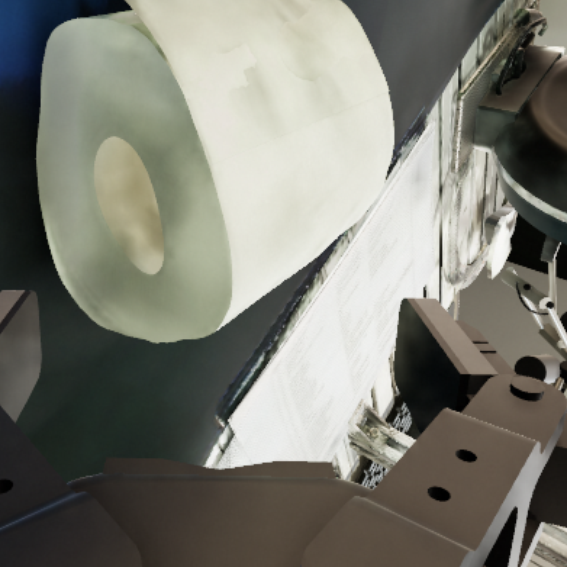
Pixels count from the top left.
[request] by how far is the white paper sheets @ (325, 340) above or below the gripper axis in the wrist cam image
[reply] 16.2 cm down.
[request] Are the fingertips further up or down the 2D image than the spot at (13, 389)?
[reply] Up.
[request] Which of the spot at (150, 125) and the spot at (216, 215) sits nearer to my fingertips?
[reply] The spot at (216, 215).
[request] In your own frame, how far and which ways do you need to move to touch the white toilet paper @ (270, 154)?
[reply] 1.6 cm to the right / 3.0 cm up / 6.0 cm forward.
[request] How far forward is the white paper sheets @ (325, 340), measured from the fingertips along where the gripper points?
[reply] 31.6 cm.
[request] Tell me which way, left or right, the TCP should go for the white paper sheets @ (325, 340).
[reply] Right.
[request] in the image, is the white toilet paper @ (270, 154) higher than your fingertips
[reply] Yes.
